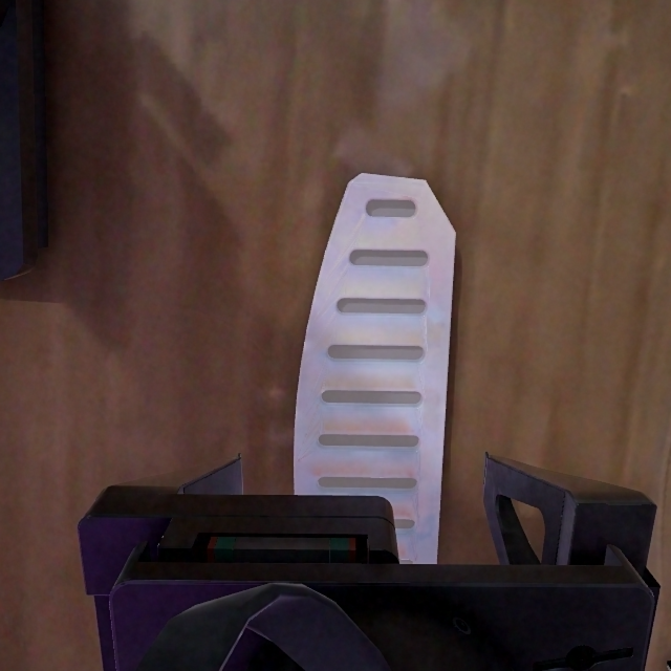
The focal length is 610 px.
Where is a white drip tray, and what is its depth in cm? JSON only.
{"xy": [387, 425], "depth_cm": 22.6}
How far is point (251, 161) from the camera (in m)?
0.230
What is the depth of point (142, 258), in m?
0.238
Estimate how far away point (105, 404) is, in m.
0.250
